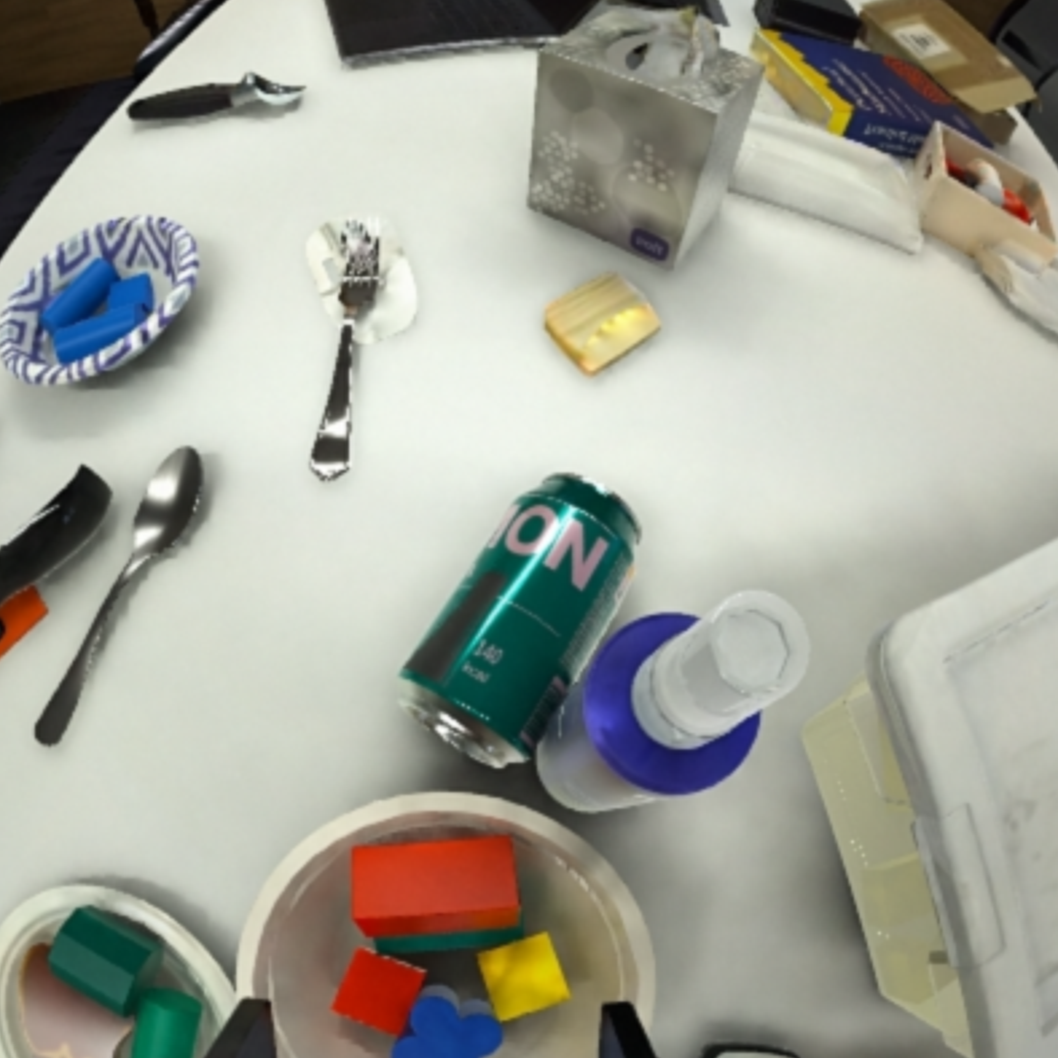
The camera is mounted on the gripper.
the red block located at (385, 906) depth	21.5 centimeters
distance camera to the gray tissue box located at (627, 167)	36.8 centimeters
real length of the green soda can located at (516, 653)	13.1 centimeters
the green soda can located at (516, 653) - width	6.2 centimeters
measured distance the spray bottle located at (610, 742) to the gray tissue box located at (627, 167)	35.9 centimeters
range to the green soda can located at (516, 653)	25.1 centimeters
